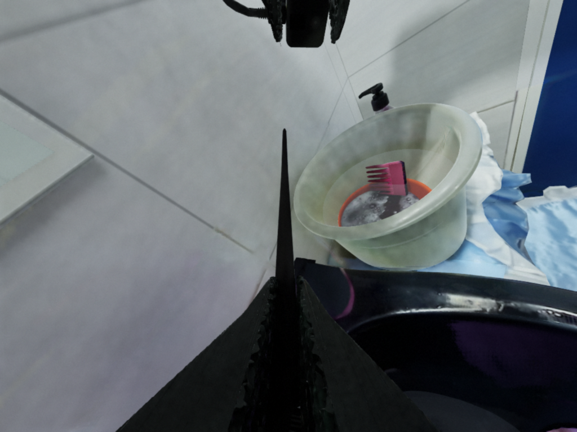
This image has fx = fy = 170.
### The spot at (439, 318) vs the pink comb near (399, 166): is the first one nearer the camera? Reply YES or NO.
YES

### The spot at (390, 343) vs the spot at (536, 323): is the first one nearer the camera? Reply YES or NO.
NO

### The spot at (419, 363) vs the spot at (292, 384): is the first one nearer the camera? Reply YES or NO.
NO

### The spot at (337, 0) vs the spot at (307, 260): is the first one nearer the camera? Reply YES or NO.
YES

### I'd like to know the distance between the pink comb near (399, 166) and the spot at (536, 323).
20.6 centimetres

